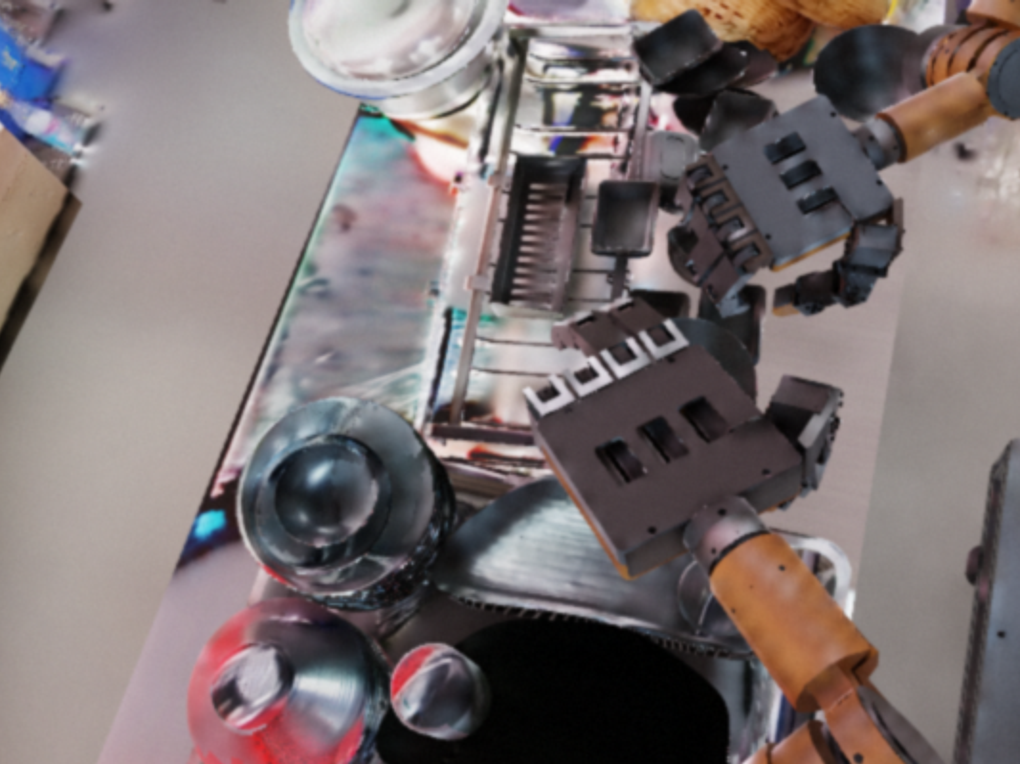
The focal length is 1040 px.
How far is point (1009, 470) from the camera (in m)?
1.38
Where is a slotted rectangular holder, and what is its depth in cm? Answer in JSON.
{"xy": [519, 290], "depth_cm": 119.6}
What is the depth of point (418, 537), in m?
0.97
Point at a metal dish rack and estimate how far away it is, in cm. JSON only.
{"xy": [521, 35], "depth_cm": 128.2}
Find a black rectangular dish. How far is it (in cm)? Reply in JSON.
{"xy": [674, 39], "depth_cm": 122.6}
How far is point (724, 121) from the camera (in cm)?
119.9
